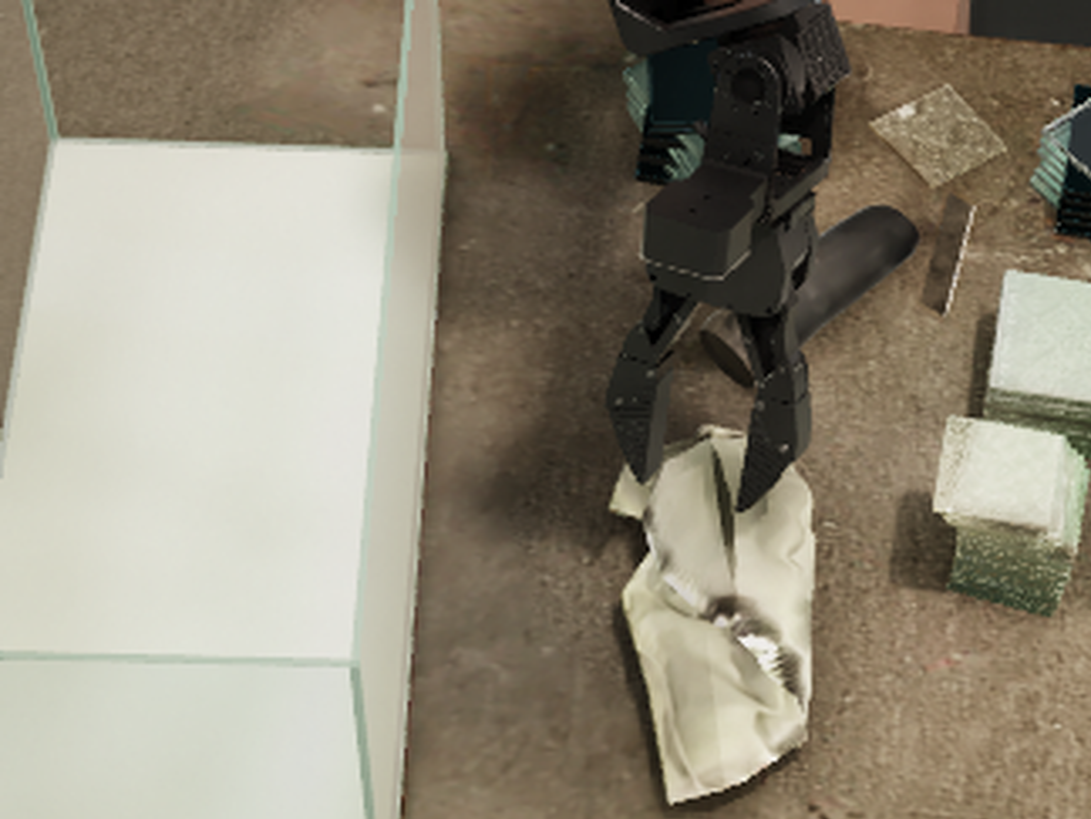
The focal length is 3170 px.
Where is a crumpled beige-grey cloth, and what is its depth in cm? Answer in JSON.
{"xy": [725, 706], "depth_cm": 179.7}
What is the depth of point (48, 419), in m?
1.907
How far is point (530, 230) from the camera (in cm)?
202.7
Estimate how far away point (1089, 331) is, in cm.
194.1
